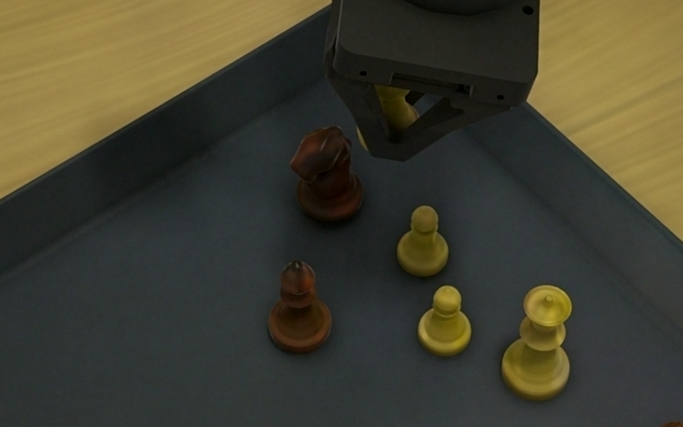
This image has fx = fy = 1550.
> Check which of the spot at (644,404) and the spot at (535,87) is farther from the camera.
the spot at (535,87)
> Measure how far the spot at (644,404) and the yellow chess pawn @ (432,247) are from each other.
around 0.107 meters
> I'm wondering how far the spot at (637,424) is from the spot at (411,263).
around 0.113 meters
